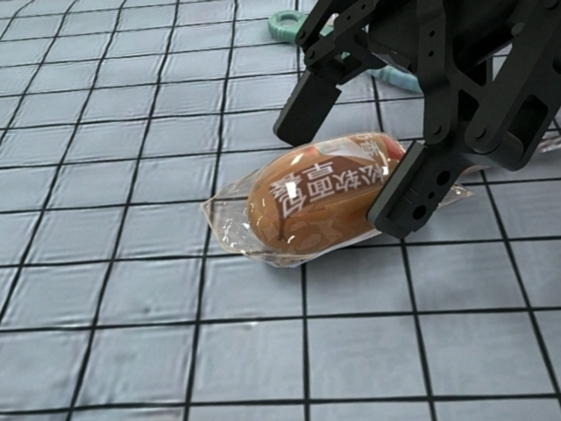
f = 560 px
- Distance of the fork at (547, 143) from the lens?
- Roughly 299 mm.
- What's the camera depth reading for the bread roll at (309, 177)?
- Roughly 250 mm.
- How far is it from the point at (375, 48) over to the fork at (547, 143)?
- Roughly 113 mm.
